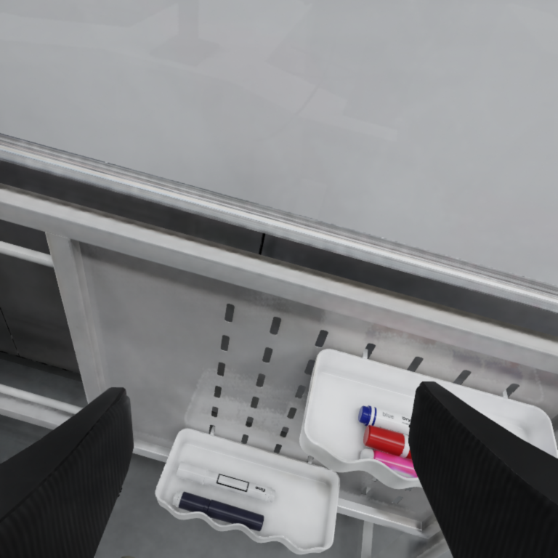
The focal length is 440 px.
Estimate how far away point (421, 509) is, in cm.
53.8
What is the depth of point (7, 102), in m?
0.267
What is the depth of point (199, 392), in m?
0.461
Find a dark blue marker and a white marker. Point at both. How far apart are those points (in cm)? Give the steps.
Dark blue marker: pixel (252, 518), depth ≈ 47.3 cm
White marker: pixel (224, 480), depth ≈ 49.4 cm
Offset in the image plane ≈ 4.5 cm
Depth offset = 49.4 - 47.3 = 2.1 cm
Total distance = √(offset in the image plane² + depth offset²) = √(4.5² + 2.1²) = 5.0 cm
